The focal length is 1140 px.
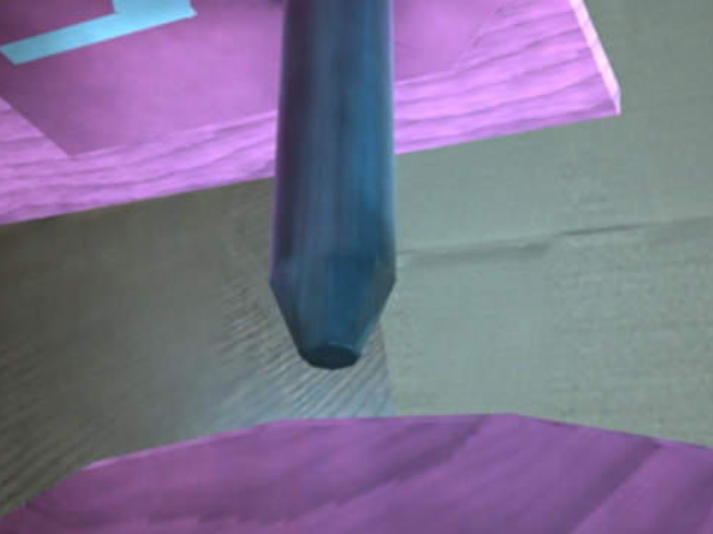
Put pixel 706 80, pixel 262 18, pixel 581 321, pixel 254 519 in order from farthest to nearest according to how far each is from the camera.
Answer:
pixel 581 321
pixel 706 80
pixel 262 18
pixel 254 519

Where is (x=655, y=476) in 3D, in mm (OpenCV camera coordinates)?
(18, 13, 69)

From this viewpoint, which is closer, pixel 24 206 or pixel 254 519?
pixel 254 519

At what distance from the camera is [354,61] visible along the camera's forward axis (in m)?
0.112

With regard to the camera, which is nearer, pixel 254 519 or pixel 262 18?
pixel 254 519

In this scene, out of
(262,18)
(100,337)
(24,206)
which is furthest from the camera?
(100,337)

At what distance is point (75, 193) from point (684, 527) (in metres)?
0.170

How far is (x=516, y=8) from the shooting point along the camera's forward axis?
0.523 ft

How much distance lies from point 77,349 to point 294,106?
0.343m

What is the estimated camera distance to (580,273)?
0.623 metres

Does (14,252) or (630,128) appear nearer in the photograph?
(14,252)

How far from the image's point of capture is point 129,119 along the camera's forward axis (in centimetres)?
15.7

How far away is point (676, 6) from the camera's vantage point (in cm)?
57.7

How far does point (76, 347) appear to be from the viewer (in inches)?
17.12

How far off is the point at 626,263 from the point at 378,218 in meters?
0.527

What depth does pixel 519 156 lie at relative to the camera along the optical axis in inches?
24.71

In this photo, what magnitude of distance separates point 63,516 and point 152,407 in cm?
40.9

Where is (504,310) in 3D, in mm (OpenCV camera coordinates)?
(84, 25, 646)

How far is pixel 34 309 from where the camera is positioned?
0.416m

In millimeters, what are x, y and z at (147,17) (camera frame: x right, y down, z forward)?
(-25, -30, 138)

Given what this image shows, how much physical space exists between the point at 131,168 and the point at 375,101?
10.6 cm

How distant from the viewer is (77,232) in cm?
44.2

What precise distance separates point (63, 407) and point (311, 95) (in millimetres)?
339
